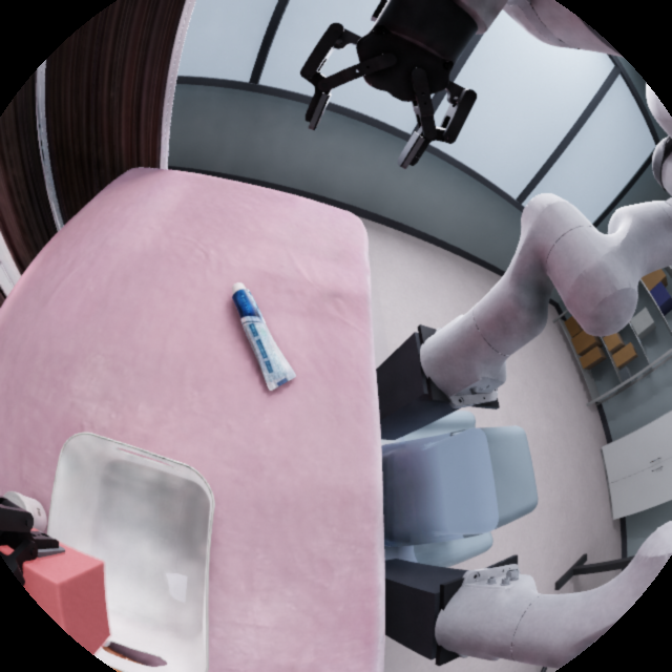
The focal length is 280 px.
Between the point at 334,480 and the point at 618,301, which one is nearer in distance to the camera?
the point at 618,301

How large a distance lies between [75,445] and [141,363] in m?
0.172

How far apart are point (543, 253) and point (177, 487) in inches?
22.49

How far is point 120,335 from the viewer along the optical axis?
1.078ft

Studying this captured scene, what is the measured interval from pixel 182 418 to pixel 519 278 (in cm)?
51.1

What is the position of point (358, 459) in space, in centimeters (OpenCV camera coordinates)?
(3.3, 17.8, 37.1)

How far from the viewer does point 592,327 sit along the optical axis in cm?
23.2

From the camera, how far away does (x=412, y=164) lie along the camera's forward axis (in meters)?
0.221

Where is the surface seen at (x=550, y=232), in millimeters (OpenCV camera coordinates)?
(296, -143, 282)

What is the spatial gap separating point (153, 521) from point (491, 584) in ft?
1.645

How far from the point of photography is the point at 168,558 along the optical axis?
206mm

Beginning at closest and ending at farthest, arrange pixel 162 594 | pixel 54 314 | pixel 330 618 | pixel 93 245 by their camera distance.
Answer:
pixel 162 594 < pixel 330 618 < pixel 54 314 < pixel 93 245

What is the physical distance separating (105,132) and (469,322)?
41.98 inches

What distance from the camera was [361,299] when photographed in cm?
55.3

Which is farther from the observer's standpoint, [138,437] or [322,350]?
[322,350]

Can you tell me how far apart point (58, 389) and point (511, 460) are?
2.565ft

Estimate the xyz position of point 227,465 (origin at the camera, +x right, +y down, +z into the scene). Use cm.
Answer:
(-13.6, 16.3, 30.3)

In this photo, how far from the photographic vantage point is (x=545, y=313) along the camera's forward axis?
34.5cm

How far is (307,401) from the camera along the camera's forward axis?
1.289 feet

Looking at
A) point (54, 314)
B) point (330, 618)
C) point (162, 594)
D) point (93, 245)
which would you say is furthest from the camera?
point (93, 245)

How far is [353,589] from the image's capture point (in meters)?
0.257

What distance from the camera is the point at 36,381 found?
22.8cm
